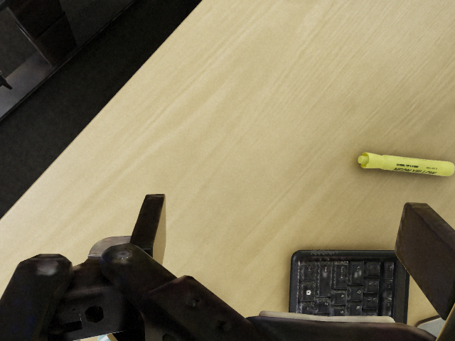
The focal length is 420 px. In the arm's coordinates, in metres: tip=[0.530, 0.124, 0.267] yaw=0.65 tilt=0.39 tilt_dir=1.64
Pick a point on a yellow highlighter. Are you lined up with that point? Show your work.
Yellow highlighter: at (418, 163)
Where the gripper would land: (170, 163)
Error right in the image ~ 0.290 m
Error up in the image ~ 0.005 m
Image right, in the arm's axes = (cos(yaw), sin(yaw)) = (cos(0.65), sin(0.65)) = (0.796, 0.605)
Image up, in the arm's axes = (-sin(yaw), cos(yaw)) = (-0.605, 0.796)
Move = error right * image right + error up * image up = 0.290 * (0.796, 0.605) + 0.005 * (-0.605, 0.796) = (0.228, 0.179) m
Target = tip + move = (0.530, 0.124) + (0.228, 0.179) = (0.758, 0.303) m
Length of the move = sqrt(0.228**2 + 0.179**2) = 0.290 m
Lined up (within 0.02 m)? 0.290 >= 0.02, so no
